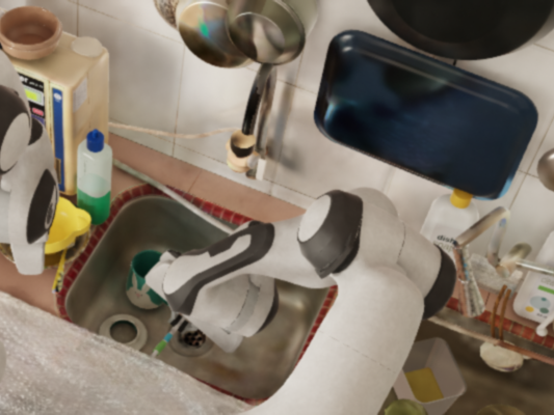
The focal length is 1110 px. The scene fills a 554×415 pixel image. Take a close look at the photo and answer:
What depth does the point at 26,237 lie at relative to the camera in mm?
1554

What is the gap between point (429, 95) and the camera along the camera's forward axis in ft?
5.582

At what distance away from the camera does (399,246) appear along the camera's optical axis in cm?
137.3

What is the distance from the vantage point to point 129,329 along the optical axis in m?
2.024

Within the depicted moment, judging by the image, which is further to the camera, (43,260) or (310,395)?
(43,260)

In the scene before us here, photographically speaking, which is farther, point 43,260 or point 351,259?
point 43,260

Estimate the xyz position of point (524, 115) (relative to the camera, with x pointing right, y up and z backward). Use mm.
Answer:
(372, 138, -1670)

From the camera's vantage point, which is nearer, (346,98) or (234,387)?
(346,98)

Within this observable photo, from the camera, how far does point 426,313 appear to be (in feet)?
4.630

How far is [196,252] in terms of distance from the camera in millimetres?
1688

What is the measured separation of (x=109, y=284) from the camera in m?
2.058

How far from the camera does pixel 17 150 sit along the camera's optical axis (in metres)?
1.187

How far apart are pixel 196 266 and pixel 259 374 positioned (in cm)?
41.0

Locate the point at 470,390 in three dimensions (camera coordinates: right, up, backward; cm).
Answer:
(35.6, -33.8, -204.6)

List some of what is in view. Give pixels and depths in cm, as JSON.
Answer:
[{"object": "dark blue tray", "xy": [370, 118], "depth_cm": 177.7}, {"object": "green liquid bottle", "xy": [100, 188], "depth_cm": 188.8}, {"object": "brown dish", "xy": [26, 22], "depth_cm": 181.9}]

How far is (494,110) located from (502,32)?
0.555 feet

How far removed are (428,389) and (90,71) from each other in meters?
0.816

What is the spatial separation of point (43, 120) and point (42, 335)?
0.356m
